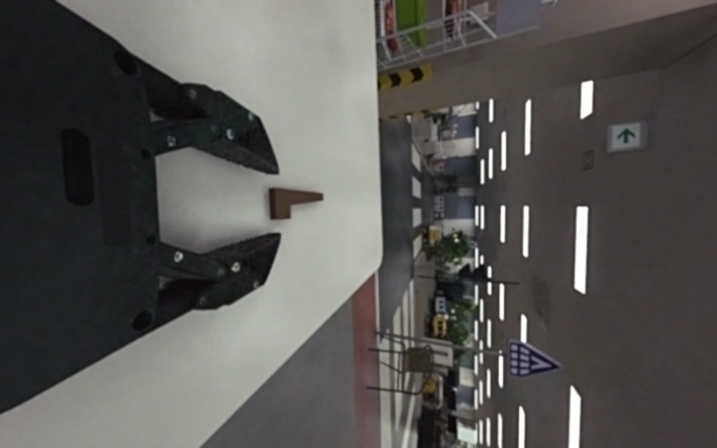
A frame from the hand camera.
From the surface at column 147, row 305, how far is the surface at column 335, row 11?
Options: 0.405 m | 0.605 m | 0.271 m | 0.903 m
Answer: 0.405 m
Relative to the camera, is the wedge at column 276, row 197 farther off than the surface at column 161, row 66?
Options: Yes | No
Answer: Yes
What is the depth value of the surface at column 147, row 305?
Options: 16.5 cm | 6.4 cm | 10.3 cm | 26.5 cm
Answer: 6.4 cm
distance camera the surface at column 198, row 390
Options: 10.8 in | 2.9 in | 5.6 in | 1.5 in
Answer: 5.6 in
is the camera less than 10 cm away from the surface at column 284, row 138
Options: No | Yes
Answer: No
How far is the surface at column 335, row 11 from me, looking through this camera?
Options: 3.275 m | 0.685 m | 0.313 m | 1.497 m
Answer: 0.313 m
